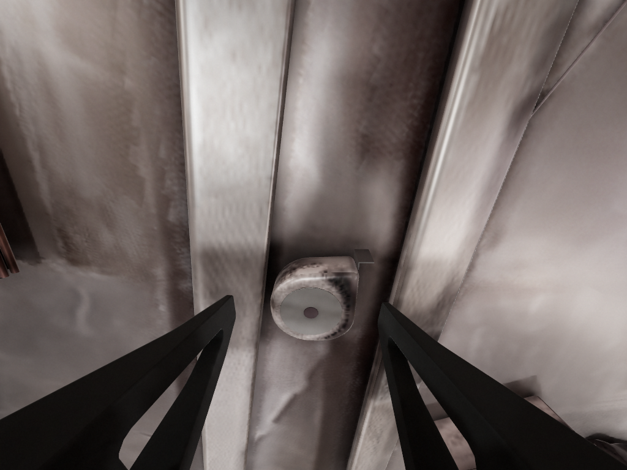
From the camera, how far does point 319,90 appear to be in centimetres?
8.5

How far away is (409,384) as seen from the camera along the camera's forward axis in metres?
0.085

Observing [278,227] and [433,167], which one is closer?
[433,167]

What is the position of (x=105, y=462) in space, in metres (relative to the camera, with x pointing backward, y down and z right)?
(-0.043, 0.044, -0.040)

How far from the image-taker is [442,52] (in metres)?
0.080

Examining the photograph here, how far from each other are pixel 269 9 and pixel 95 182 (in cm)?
10.1

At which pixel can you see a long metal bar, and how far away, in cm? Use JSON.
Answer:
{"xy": [469, 163], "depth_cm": 8.6}

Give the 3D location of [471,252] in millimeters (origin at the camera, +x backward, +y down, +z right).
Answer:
(-106, 8, 74)

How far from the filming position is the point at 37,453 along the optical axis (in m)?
0.035

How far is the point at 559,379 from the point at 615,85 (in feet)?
0.590

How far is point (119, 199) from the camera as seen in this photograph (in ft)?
0.340

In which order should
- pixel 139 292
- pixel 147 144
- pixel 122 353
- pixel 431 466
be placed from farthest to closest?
pixel 122 353, pixel 139 292, pixel 147 144, pixel 431 466

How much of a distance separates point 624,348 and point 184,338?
0.249 m

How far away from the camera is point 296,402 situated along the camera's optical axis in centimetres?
16.9

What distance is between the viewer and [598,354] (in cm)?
14.4

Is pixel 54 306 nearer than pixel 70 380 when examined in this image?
Yes

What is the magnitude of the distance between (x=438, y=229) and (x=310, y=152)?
6.4 centimetres

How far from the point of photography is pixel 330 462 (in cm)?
20.8
